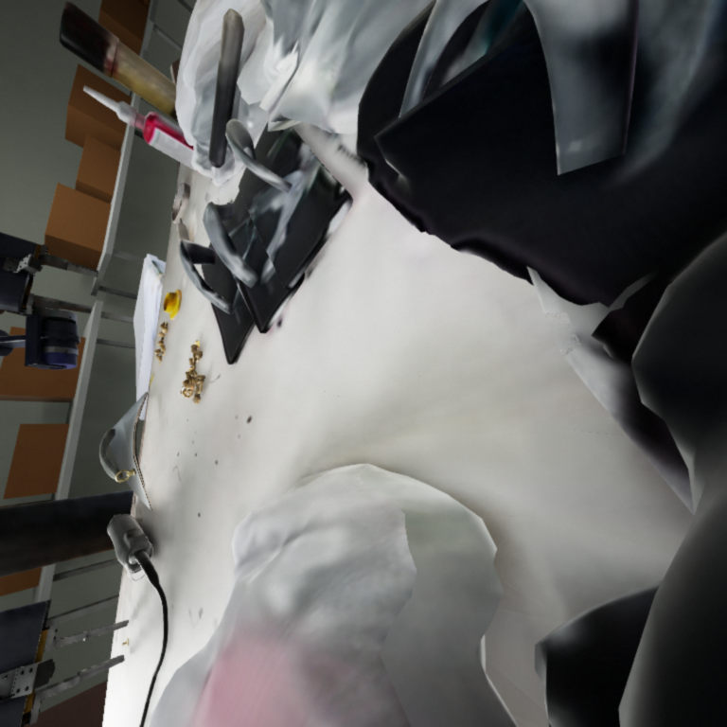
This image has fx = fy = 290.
Q: Guess how far the grey electric screwdriver at pixel (x=130, y=530) is from the lens. Roughly is fine.
A: 44 cm
Q: Does point (x=448, y=139) lie beyond 24 cm of the camera? Reply YES or NO.
A: NO
Q: what is distance of the black leather panel at pixel (x=128, y=423) to the camera
Roughly is fine.
A: 56 cm
